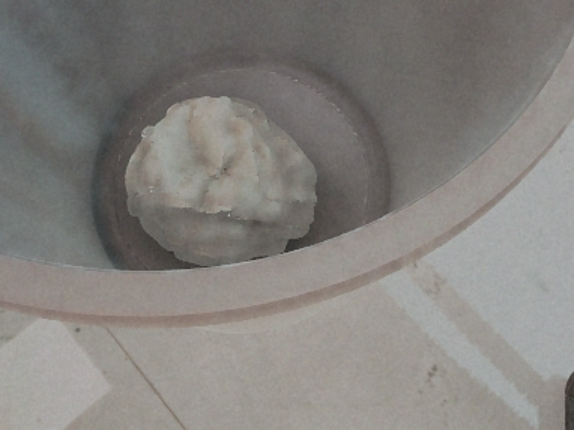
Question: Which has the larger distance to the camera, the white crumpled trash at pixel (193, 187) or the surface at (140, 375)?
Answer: The surface at (140, 375).

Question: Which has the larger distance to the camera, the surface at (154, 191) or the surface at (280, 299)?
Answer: The surface at (154, 191).

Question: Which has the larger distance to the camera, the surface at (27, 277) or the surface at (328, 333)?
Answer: The surface at (328, 333).

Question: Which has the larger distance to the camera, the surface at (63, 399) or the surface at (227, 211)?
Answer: The surface at (63, 399).

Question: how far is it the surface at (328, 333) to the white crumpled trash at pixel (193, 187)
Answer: 426 mm.

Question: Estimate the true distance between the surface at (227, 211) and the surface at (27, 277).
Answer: 162 mm.

